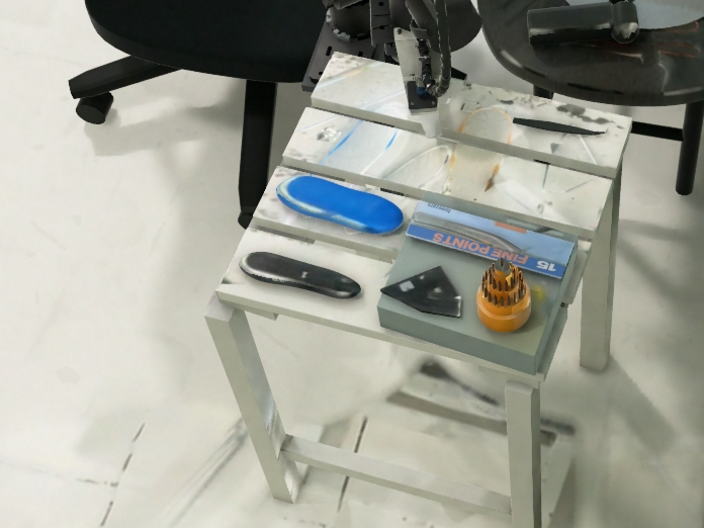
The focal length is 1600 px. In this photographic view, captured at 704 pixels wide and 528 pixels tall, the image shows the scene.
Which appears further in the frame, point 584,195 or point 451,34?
point 584,195

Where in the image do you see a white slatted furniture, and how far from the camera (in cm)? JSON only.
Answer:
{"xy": [333, 150], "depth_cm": 177.2}

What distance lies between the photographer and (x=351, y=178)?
176.5cm

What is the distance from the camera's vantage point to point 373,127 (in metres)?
1.782

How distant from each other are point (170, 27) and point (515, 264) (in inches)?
31.13

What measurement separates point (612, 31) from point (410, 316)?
0.547m

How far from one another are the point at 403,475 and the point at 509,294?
1.696ft

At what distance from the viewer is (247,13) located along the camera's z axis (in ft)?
7.227

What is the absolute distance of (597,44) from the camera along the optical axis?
6.485 ft

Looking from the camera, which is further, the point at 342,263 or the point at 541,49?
the point at 541,49

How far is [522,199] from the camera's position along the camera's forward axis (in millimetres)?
1713

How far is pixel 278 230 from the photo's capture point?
1744mm

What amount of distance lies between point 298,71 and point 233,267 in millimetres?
542

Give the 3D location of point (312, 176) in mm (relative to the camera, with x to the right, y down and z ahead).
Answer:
(-43, -95, 1734)

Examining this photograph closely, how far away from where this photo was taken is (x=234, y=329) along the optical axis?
1.747 meters

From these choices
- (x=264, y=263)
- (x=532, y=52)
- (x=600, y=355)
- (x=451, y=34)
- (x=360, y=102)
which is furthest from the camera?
(x=600, y=355)

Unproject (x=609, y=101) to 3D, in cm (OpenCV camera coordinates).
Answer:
(31.3, -19.7, 195.5)

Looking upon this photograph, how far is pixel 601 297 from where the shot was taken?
2.040 meters
